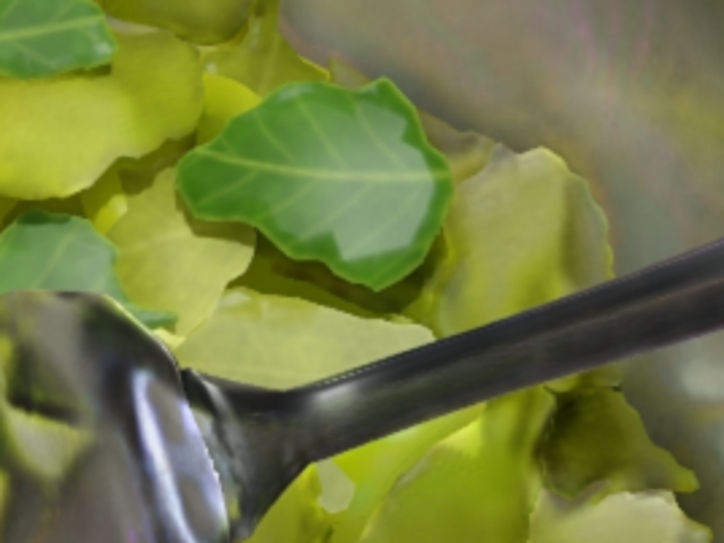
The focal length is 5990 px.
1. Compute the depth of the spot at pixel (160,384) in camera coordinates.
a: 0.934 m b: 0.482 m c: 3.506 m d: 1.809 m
a: 0.934 m
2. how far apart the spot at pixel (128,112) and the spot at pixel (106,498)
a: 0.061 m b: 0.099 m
b: 0.099 m
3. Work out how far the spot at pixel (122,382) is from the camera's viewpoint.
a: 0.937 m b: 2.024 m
a: 0.937 m
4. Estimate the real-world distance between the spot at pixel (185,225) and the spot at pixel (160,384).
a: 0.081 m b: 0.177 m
a: 0.081 m
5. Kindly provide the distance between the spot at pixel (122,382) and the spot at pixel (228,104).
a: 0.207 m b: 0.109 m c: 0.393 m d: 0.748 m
b: 0.109 m
